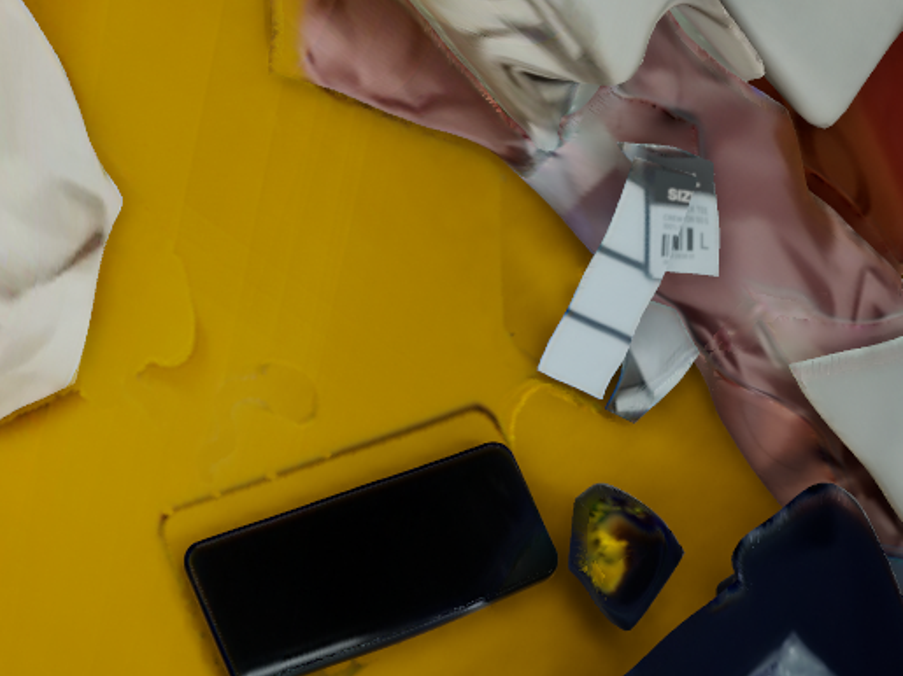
Can you estimate how wide the black phone at (x=300, y=577) actually is? I need it in feet. Leave out the unit. Answer: 0.3
Let me know the length of the black phone at (x=300, y=577). I need it in feet. Leave out the unit. Answer: 0.6
